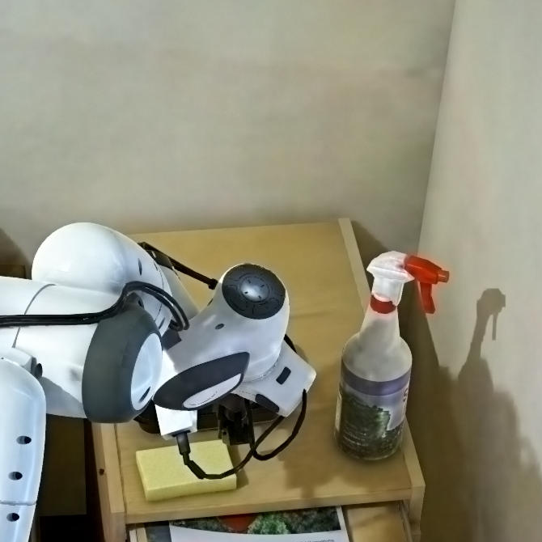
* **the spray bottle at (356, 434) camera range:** 2.36 metres
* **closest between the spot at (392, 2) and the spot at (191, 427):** the spot at (191, 427)
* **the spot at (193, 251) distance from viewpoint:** 2.67 metres
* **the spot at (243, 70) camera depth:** 2.56 metres
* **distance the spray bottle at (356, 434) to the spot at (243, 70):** 0.53 metres
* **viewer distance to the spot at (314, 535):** 2.33 metres
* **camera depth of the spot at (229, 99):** 2.59 metres
